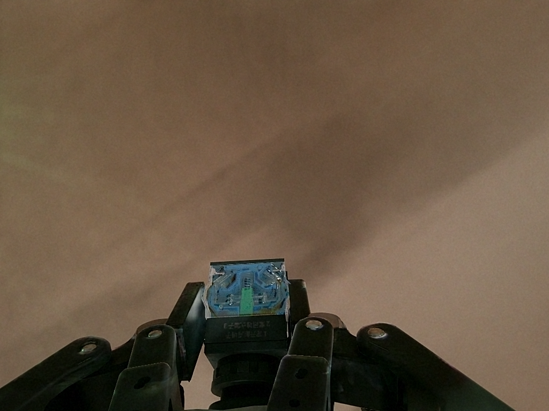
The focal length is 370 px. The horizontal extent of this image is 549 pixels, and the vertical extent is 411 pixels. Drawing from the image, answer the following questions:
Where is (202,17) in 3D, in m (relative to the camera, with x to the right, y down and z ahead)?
(-0.052, -0.137, 0.270)

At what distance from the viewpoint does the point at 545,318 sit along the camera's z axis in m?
0.25

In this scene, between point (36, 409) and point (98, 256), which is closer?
point (36, 409)

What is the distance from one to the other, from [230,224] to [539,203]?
0.21 m

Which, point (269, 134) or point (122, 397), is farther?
point (269, 134)

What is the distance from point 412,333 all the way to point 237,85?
0.686ft

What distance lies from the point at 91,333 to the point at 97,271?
1.65 inches

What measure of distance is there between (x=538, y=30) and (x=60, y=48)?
1.130ft

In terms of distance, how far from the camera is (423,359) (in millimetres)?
96

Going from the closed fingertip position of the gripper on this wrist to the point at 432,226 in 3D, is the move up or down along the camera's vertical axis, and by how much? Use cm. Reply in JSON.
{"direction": "up", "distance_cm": 2.9}

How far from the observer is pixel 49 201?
0.855 ft

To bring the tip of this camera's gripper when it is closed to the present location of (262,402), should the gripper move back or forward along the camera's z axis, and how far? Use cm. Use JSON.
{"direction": "back", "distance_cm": 3.7}

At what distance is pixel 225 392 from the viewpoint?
0.443 feet

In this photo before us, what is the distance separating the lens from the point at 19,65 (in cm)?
26.9

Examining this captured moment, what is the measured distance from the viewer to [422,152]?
25.9cm

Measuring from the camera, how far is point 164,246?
25.7cm

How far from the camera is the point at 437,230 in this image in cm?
25.4

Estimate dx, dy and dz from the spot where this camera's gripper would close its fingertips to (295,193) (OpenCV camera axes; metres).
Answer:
(0.025, -0.052, 0.095)

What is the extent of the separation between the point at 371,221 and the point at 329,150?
0.06m

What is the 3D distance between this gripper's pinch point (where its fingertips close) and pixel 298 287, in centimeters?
2.6

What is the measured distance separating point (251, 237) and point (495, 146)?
18.1 centimetres

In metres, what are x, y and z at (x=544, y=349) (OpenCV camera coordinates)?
(0.180, 0.096, 0.247)

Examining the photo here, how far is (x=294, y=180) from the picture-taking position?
0.26 metres

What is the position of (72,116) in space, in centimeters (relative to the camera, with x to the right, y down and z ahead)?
(-14.4, -6.3, 26.6)

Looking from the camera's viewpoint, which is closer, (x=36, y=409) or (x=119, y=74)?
(x=36, y=409)
